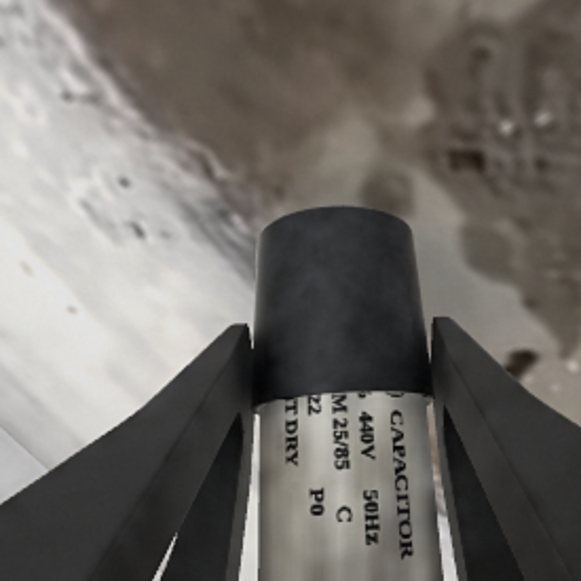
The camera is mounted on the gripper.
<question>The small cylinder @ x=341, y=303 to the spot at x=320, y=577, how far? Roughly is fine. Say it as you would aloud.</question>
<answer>four centimetres</answer>
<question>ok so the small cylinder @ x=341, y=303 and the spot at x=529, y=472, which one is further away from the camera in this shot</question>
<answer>the small cylinder @ x=341, y=303</answer>
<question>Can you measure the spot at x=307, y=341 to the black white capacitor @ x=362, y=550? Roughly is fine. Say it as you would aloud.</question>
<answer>three centimetres</answer>
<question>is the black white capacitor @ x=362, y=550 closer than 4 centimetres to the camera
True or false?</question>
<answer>false</answer>
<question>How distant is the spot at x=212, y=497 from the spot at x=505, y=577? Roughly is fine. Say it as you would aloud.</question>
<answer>four centimetres</answer>
